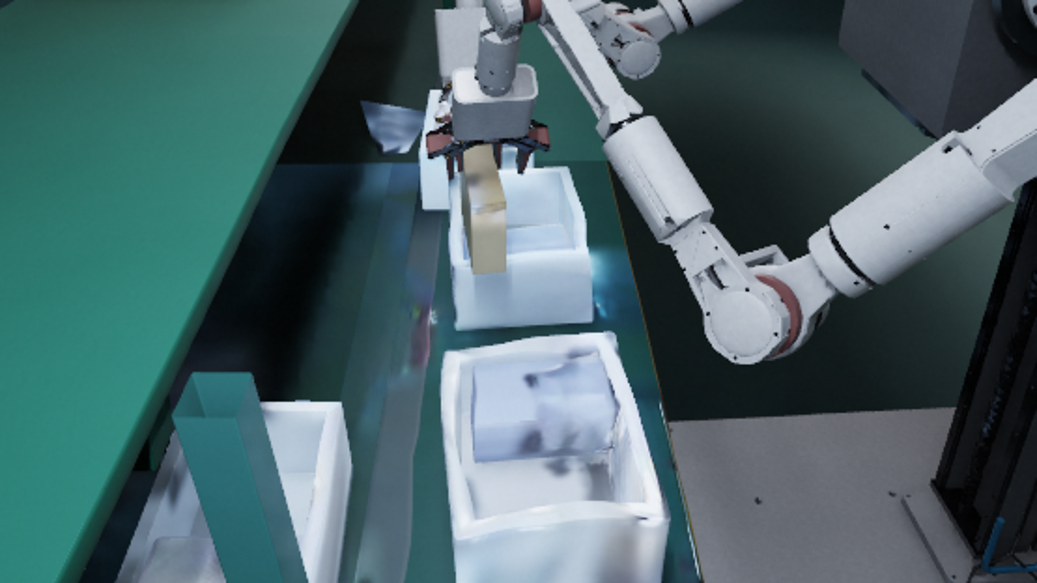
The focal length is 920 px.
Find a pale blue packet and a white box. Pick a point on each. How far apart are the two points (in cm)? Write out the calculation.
Pale blue packet: at (507, 412), depth ≈ 99.6 cm
White box: at (608, 548), depth ≈ 86.4 cm
Gap in the image plane ≈ 13.4 cm
Depth gap = 99.6 − 86.4 = 13.2 cm
Straight-line distance = √(gap in the image plane² + depth gap²) = √(13.4² + 13.2²) = 18.8 cm
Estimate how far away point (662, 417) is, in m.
1.130
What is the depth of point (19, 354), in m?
0.539
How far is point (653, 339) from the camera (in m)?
2.436
